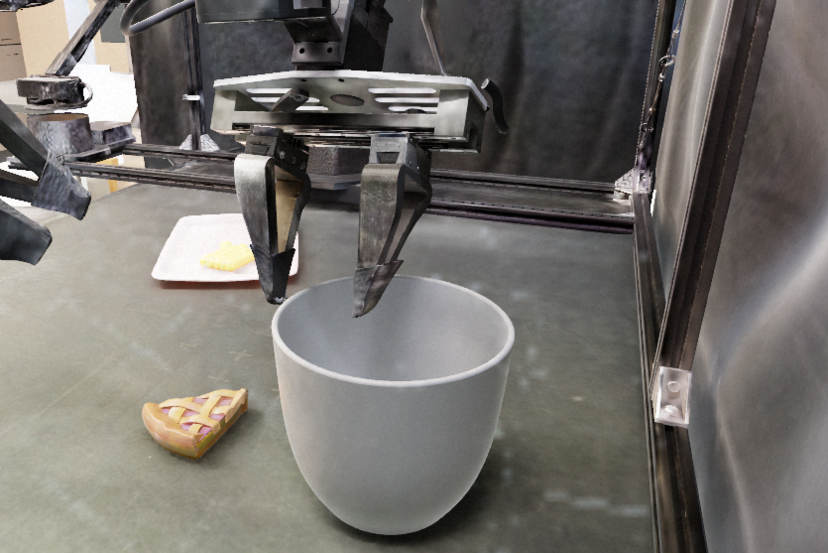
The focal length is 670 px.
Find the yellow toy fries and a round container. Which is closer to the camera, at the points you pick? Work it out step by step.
Yellow toy fries: pixel (224, 258), depth ≈ 70.5 cm
Round container: pixel (417, 390), depth ≈ 29.3 cm
Comparison: 29.3 < 70.5
Closer: round container
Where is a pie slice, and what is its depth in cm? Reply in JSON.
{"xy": [209, 417], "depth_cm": 43.4}
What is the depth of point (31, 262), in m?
0.271
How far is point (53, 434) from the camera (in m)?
0.442
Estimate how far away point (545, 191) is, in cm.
100.6
